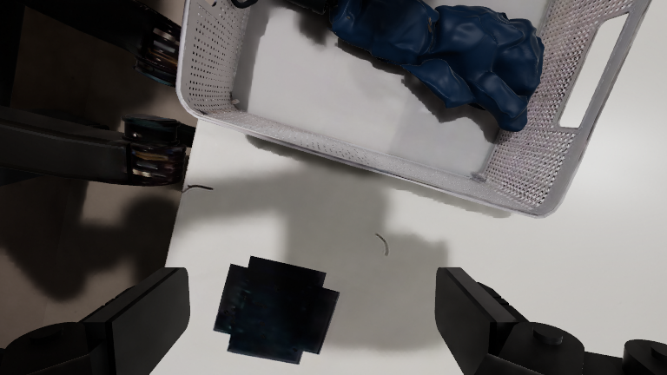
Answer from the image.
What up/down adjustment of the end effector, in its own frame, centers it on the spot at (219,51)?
up by 5.5 inches
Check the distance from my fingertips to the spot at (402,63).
approximately 11.5 inches
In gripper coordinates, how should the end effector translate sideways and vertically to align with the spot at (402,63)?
right by 3.2 inches and up by 5.5 inches
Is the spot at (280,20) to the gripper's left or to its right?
left
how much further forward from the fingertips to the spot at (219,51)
approximately 7.9 inches
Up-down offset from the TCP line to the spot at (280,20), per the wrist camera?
up by 7.4 inches
